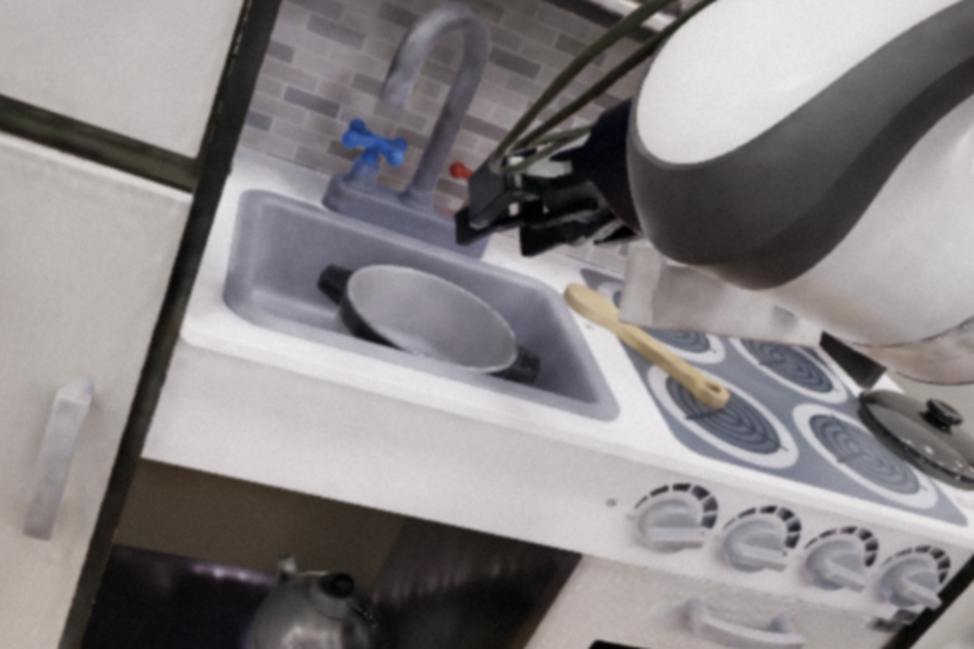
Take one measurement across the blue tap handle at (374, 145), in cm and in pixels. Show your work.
Real size ≈ 4.5 cm
Endpoints: (344, 133), (404, 158)
Apparent size = √((404 - 344)² + (158 - 133)²) = 65 px
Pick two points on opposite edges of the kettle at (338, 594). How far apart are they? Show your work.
Real size ≈ 3.8 cm
Endpoints: (338, 573), (338, 617)
Apparent size = 617 - 573 = 44 px
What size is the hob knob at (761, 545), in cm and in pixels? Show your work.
Real size ≈ 4.1 cm
Endpoints: (722, 548), (784, 544)
Apparent size = √((784 - 722)² + (548 - 544)²) = 62 px
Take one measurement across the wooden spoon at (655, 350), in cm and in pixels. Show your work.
Real size ≈ 14.6 cm
Endpoints: (566, 287), (726, 401)
Apparent size = √((726 - 566)² + (401 - 287)²) = 196 px
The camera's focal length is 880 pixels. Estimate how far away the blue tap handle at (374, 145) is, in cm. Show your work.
Depth = focal length × real size / apparent size = 880 × 4.5 / 65 = 60.9 cm
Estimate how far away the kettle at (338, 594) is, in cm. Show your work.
Depth = focal length × real size / apparent size = 880 × 3.8 / 44 = 76.0 cm
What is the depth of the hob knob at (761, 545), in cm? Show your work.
Depth = focal length × real size / apparent size = 880 × 4.1 / 62 = 58.2 cm
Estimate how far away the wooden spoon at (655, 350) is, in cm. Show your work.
Depth = focal length × real size / apparent size = 880 × 14.6 / 196 = 65.6 cm
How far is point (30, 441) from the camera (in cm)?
47.0
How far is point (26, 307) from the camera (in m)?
0.431
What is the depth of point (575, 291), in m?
0.686
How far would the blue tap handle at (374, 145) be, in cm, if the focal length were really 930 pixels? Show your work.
Depth = focal length × real size / apparent size = 930 × 4.5 / 65 = 64.4 cm
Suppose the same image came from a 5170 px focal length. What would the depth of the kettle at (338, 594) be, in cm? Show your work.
Depth = focal length × real size / apparent size = 5170 × 3.8 / 44 = 446.5 cm
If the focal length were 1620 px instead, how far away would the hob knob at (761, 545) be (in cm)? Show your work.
Depth = focal length × real size / apparent size = 1620 × 4.1 / 62 = 107.1 cm
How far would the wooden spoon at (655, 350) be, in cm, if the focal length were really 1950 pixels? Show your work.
Depth = focal length × real size / apparent size = 1950 × 14.6 / 196 = 145.3 cm
